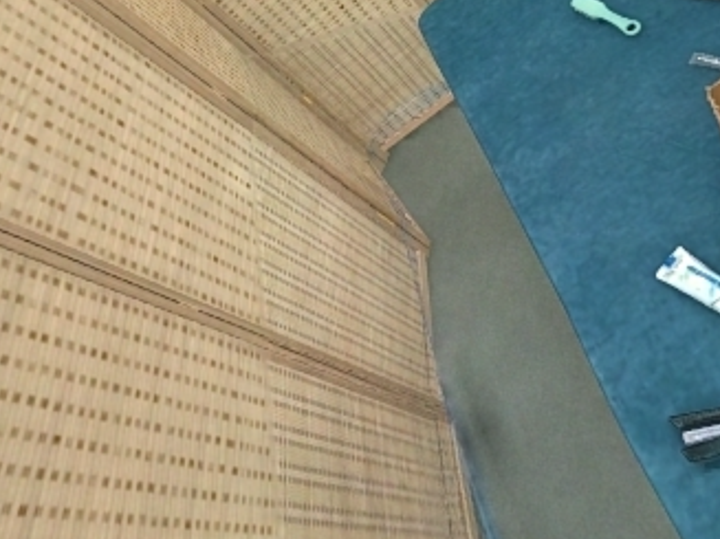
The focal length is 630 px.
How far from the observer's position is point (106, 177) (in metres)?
1.17

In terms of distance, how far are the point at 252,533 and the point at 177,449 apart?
7.88 inches

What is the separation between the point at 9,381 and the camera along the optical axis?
93.1 centimetres

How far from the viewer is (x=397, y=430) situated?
161.2 centimetres

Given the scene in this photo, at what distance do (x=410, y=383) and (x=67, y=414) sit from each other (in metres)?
0.95

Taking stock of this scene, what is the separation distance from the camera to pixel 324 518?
130.5 cm

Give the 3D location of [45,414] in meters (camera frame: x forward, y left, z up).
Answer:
(0.953, 0.401, -0.185)

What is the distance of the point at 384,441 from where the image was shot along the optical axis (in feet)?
5.09

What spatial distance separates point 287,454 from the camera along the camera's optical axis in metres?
1.28

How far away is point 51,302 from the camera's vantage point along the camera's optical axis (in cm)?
101.2

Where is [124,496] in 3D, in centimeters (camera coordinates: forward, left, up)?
(100.2, 31.3, -31.1)

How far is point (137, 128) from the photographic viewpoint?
4.131 feet

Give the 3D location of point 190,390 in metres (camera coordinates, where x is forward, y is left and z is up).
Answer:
(1.155, 0.266, -0.195)

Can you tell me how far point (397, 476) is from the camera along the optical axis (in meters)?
1.54

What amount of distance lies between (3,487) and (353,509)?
2.258ft
